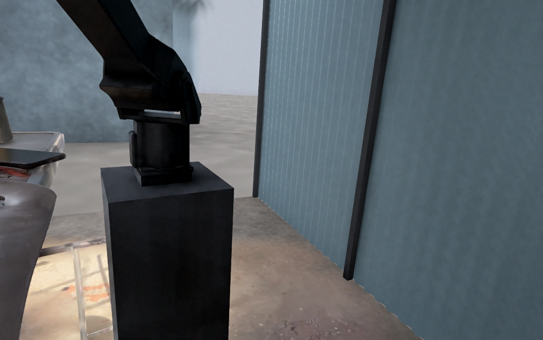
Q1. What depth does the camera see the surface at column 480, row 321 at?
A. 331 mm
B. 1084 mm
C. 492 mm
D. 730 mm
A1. B

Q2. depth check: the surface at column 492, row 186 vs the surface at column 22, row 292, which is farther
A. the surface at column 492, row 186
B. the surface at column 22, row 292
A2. A

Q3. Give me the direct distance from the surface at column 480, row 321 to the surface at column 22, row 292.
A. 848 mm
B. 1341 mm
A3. B

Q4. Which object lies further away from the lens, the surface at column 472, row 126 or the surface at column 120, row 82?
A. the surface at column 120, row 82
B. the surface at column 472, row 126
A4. B

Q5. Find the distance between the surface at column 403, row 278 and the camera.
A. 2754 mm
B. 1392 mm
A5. B

